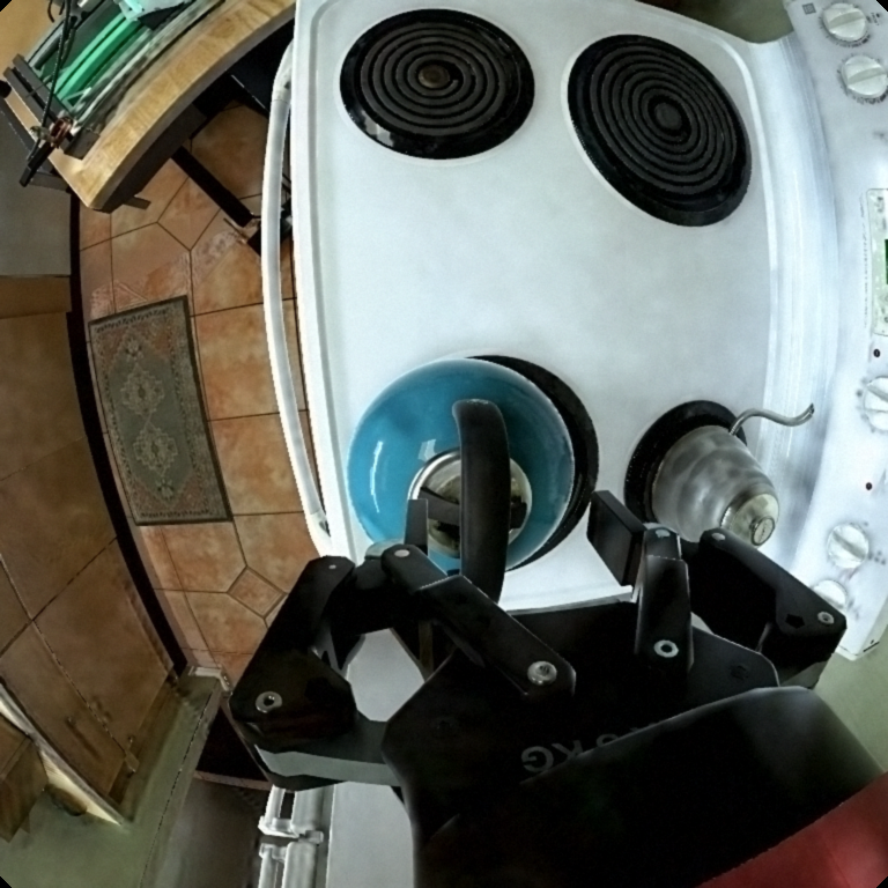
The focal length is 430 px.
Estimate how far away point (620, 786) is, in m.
0.03
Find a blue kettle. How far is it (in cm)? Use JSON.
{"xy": [437, 412], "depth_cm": 30.6}
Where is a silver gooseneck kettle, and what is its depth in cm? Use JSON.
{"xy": [693, 504], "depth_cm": 38.2}
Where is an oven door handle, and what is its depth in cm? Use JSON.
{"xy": [302, 464], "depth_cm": 48.7}
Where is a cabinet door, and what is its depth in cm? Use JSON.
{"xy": [75, 523], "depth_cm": 103.3}
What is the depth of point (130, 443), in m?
1.27
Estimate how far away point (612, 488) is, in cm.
45.5
